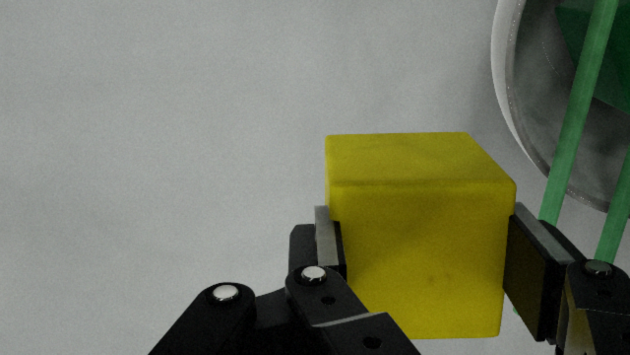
**Work out how far the point at (431, 310) is from the green stick at pixel (558, 188).
(a) 10.1 cm
(b) 6.4 cm
(c) 15.8 cm**
a

**Check the photo: how much farther is the green stick at pixel (558, 188) than the point at (433, 323)?
(a) 6.7 cm
(b) 4.5 cm**
a

**How much farther than the point at (344, 210) is the point at (87, 129) from the camera?
(a) 27.2 cm
(b) 15.6 cm**
b

**How far would I have to move to get from the point at (344, 210) to the point at (579, 34) in a straight line?
(a) 17.9 cm
(b) 8.9 cm**
a

**which is deeper the point at (91, 192) or the point at (431, 310)
(a) the point at (431, 310)
(b) the point at (91, 192)**
b

**Which is more close to camera, the point at (579, 34) or the point at (254, 250)?
(a) the point at (579, 34)
(b) the point at (254, 250)**
a

